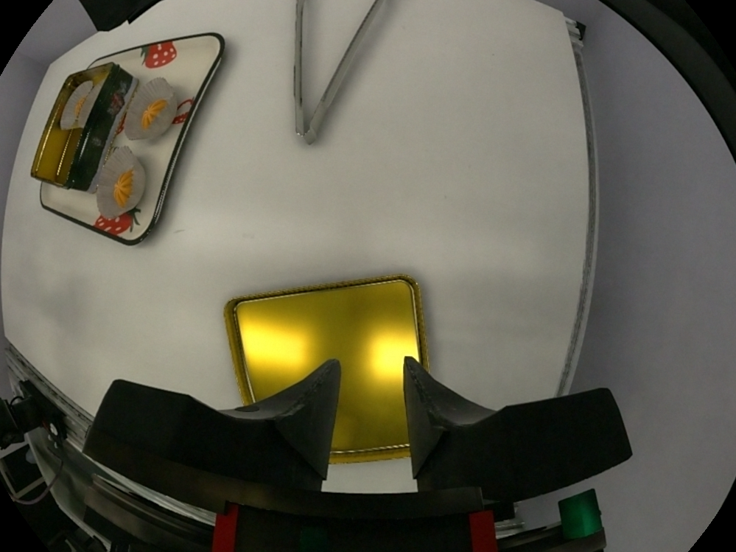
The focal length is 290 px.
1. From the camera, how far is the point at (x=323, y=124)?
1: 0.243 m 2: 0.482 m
1
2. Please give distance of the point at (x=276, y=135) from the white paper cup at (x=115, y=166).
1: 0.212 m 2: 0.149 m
1
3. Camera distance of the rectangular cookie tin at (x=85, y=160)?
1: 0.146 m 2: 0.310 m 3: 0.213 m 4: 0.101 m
3
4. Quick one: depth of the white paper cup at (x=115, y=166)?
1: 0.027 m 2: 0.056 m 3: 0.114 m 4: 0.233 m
4
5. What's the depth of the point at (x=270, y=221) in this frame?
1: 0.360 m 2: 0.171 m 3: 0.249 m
3
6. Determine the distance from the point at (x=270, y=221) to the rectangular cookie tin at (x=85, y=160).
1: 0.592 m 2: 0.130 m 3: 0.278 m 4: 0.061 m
3
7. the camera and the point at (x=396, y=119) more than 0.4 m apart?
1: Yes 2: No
2
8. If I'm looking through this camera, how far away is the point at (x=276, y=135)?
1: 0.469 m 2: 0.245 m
2
